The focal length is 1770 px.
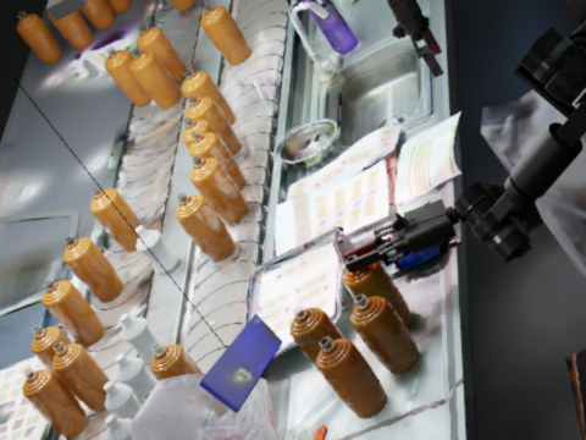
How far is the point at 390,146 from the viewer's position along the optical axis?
4.239 metres

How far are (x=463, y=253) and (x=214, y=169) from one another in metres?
0.757

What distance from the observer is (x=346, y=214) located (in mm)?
4143

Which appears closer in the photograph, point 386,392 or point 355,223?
point 386,392

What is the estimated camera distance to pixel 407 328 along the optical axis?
3.704m

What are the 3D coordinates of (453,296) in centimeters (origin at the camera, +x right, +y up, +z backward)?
(33.3, -15.8, -367.3)

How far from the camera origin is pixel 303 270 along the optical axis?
3.985 meters

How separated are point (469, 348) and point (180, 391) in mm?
588

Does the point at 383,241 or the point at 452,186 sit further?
the point at 452,186

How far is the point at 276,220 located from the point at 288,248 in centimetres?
11.6

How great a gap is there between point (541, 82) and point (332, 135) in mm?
1335

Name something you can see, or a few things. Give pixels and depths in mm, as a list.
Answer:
- gold stripe sheet [429,146]: 4166 mm
- orange-brown bottle [70,370]: 3975 mm
- amber bottle [200,223]: 4199 mm
- white patterned sheet [366,153]: 4289 mm
- printed label sheet [327,212]: 4195 mm

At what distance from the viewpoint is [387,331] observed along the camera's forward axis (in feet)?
11.563

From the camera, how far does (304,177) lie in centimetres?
439.3

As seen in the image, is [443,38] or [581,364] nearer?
[581,364]

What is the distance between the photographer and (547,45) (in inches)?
120.43

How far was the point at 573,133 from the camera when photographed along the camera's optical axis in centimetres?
311.0

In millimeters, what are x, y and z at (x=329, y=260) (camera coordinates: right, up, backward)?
(80, -91, -3946)
